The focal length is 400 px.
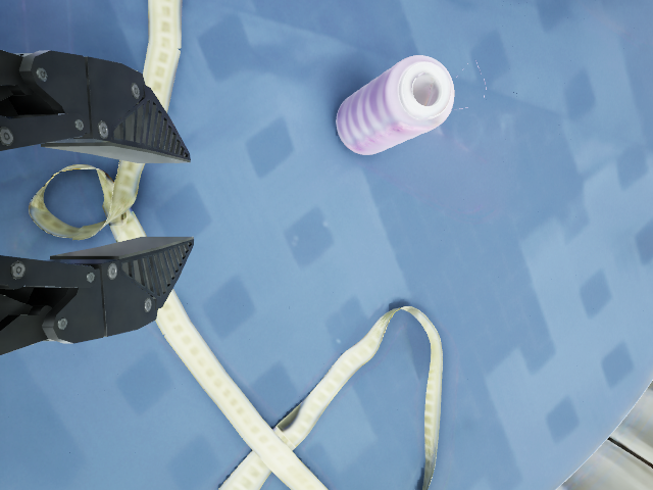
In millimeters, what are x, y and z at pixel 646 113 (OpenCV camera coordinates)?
(301, -123, 378)

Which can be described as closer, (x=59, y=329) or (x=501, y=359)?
(x=59, y=329)

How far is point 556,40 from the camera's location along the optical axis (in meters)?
0.35

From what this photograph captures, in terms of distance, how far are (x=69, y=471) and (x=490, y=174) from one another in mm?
399

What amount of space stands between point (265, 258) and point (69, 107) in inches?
7.97

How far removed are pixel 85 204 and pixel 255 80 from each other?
14.7cm

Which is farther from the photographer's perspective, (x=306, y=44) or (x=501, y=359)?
(x=501, y=359)

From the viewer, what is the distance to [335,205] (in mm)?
316

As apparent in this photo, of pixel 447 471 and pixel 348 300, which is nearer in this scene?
pixel 348 300

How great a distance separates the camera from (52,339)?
0.358 feet

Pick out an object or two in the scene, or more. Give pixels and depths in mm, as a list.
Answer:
- lilac thread spool (416, 108): 211 mm
- yellow measuring tape (274, 448): 317 mm

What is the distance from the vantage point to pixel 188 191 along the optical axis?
0.949ft

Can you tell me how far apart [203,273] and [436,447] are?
24.6 centimetres

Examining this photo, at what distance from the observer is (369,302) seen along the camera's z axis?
13.03 inches

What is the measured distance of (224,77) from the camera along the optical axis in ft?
0.94

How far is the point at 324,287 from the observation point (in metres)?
0.32

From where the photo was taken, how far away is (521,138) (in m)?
0.35

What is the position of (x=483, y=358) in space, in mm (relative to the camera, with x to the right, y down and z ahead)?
(141, 103, 362)
